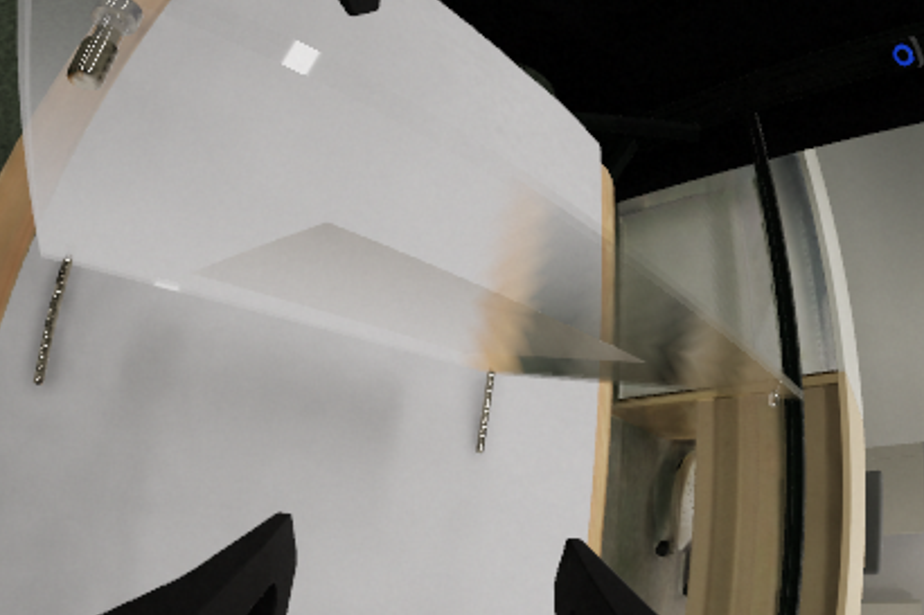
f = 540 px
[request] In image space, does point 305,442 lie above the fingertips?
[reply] Yes.
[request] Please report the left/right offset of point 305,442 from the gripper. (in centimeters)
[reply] Approximately 9.0 centimeters left.
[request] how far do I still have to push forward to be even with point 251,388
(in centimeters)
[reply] Around 17.9 centimeters to go.
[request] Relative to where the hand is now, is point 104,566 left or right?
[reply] Looks like left.
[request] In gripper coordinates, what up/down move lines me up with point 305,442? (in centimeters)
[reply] Move 9.6 centimeters down.
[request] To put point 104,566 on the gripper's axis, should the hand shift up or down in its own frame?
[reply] It's down.
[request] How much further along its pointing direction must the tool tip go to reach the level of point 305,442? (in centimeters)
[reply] 18.3 centimeters or so.
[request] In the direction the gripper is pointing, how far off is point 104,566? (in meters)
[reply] About 0.072 meters, forward only.
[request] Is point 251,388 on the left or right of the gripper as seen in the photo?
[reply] Left for point 251,388.
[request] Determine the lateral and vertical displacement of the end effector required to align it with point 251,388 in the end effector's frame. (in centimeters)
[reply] It's 11.6 centimeters left and 5.8 centimeters down in the gripper's frame.
